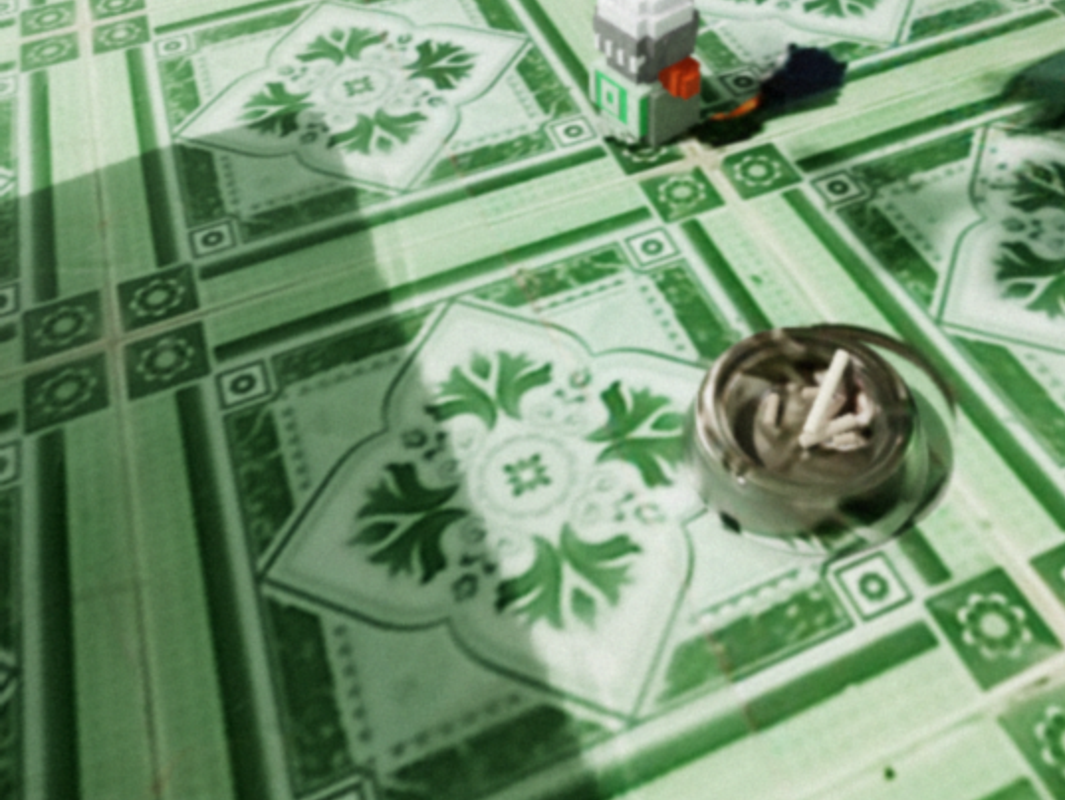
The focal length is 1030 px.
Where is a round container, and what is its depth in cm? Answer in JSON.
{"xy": [764, 491], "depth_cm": 38.1}
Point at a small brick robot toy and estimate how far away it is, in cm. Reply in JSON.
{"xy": [659, 74], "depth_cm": 54.5}
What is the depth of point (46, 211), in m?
0.551
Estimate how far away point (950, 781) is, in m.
0.333
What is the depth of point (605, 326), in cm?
47.7
